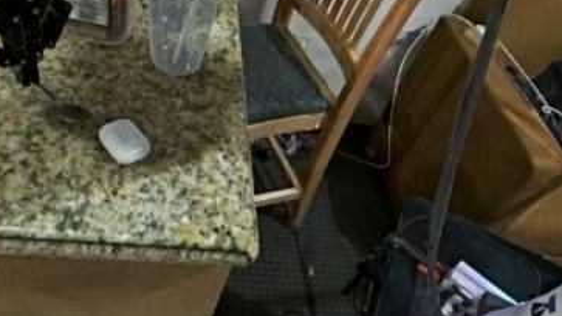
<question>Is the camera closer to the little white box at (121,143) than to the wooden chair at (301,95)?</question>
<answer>Yes</answer>
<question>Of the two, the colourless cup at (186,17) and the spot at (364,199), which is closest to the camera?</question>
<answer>The colourless cup at (186,17)</answer>
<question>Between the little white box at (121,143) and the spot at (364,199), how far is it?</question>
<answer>Roughly 153.4 centimeters</answer>
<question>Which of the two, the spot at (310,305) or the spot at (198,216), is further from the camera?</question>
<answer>The spot at (310,305)</answer>
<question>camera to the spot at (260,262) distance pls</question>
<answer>Roughly 157.7 centimeters</answer>
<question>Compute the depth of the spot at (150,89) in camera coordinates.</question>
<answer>Roughly 59.4 centimeters</answer>
